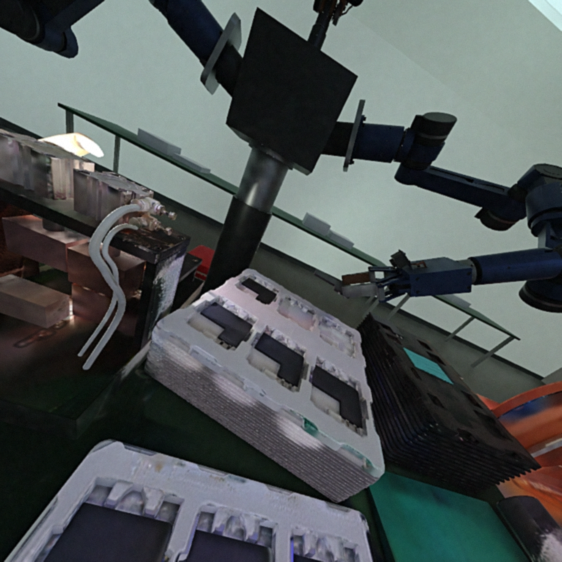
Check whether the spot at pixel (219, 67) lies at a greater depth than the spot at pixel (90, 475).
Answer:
Yes.
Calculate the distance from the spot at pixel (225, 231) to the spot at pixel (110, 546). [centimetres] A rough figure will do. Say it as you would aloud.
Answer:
Sixty-nine centimetres.
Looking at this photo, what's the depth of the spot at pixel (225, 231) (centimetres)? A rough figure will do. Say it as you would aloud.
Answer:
Seventy-one centimetres.
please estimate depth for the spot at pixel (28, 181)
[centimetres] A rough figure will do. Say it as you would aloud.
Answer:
Eighteen centimetres.
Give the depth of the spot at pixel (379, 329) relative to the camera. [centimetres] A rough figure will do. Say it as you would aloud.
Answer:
Forty-six centimetres.
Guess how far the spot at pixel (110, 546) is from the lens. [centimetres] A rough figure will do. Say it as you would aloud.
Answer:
Fifteen centimetres.
